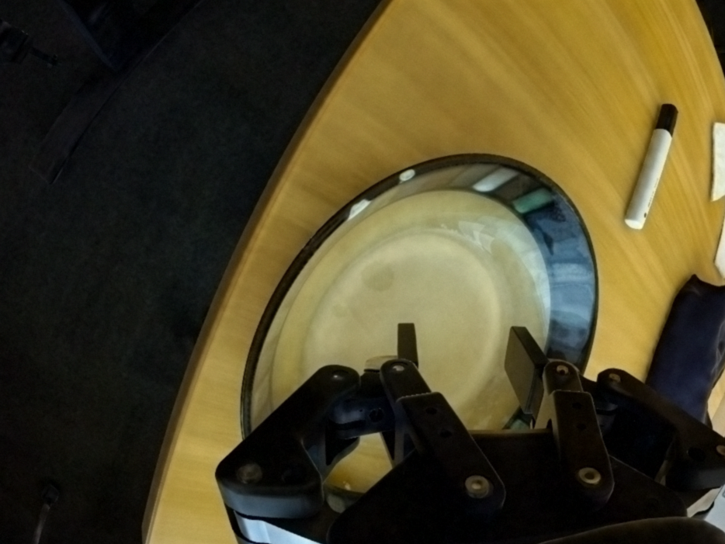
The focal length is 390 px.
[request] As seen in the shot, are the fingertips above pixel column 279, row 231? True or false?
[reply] false
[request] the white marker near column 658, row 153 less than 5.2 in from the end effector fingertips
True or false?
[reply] false
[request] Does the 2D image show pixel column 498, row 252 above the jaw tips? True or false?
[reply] true
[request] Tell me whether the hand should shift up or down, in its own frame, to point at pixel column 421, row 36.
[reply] up
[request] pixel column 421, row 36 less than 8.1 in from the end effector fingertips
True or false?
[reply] true
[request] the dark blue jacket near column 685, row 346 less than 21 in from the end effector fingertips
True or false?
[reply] true
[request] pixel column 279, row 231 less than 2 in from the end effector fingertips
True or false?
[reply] false
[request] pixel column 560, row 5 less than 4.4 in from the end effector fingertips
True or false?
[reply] false
